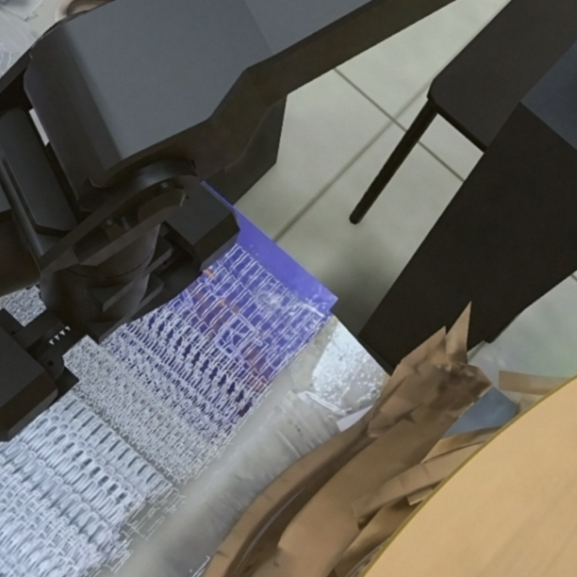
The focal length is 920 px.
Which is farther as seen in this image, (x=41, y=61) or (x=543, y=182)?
(x=543, y=182)

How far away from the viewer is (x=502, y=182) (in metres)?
0.863

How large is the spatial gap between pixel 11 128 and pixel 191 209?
16.7 cm

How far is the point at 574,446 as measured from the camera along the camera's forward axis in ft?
0.855

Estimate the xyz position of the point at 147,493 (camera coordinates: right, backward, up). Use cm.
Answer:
(-9.7, -62.9, -14.2)

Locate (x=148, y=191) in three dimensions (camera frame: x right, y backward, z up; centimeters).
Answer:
(-5.2, -34.4, 3.6)

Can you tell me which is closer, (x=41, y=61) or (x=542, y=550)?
(x=542, y=550)

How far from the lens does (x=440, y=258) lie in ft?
3.597

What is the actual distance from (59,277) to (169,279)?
0.104m

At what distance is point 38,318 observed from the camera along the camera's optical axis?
486mm

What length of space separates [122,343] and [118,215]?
0.310 metres

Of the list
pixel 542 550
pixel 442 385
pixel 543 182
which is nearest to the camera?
pixel 542 550

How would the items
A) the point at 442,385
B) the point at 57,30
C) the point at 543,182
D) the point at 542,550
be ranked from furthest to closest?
1. the point at 543,182
2. the point at 442,385
3. the point at 57,30
4. the point at 542,550

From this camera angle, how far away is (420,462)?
1.819 ft

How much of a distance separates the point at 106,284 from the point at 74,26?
0.139m

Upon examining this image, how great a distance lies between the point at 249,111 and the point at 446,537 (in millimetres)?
184

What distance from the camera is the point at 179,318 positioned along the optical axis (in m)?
0.658

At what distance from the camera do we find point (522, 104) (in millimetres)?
750

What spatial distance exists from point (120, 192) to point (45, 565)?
34.2cm

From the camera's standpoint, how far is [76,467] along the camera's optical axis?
0.626 metres

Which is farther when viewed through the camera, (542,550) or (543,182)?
(543,182)

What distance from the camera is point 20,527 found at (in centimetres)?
59.8

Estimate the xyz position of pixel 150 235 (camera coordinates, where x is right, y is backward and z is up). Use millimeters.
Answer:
(-64, -425, 24)
